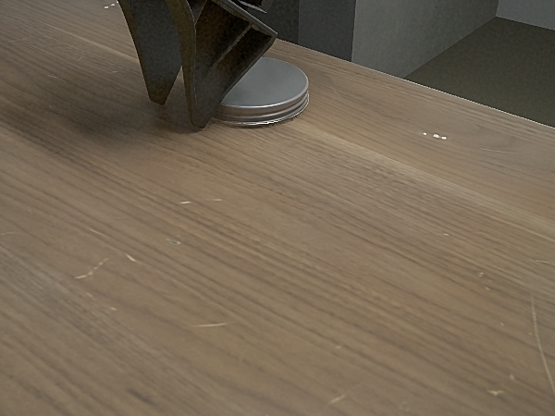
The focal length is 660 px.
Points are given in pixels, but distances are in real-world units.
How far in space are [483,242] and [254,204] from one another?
0.129 metres

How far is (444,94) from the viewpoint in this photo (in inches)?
19.34

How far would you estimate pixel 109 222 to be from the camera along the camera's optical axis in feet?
1.195

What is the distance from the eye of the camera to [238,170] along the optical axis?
406mm

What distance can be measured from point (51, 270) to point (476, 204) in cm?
23.7

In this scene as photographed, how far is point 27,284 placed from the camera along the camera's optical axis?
32.5cm

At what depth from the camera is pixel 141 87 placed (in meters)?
0.495

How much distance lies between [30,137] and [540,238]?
323 mm

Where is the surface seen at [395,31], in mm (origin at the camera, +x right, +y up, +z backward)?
(416, 622, -2294)

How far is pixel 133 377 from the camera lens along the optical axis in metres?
0.280

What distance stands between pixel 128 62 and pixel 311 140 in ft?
0.611

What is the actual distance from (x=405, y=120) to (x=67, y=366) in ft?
0.925

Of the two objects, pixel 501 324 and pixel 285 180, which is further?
pixel 285 180

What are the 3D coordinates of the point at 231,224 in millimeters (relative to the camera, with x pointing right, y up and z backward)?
(-25, -9, -364)

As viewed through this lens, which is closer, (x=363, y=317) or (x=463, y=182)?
(x=363, y=317)

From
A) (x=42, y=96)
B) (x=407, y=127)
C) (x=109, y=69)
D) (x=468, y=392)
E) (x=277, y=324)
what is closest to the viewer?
(x=468, y=392)

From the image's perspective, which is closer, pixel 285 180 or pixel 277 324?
pixel 277 324

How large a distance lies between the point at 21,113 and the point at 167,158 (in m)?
0.123

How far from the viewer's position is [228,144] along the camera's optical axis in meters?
0.431

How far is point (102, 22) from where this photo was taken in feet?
1.961

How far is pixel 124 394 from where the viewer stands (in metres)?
0.273

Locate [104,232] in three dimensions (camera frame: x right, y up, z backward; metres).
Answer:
(-0.093, -0.013, -0.357)

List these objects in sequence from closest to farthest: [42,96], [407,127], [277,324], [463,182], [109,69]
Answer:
[277,324] < [463,182] < [407,127] < [42,96] < [109,69]
